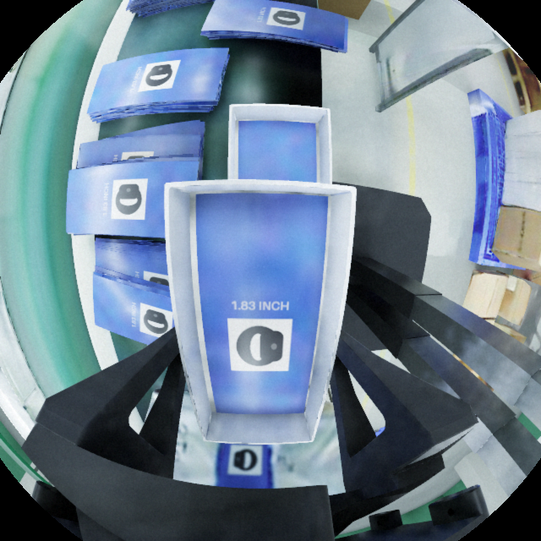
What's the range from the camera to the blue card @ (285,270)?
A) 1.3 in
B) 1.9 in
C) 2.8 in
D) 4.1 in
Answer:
D
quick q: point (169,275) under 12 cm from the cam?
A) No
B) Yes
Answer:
B
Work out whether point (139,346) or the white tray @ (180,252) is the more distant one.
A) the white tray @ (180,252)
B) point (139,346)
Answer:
B
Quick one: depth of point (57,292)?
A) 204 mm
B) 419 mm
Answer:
A
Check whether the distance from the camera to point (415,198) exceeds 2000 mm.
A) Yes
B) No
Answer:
B
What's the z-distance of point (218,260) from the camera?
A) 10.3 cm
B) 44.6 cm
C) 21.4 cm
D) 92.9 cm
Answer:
A
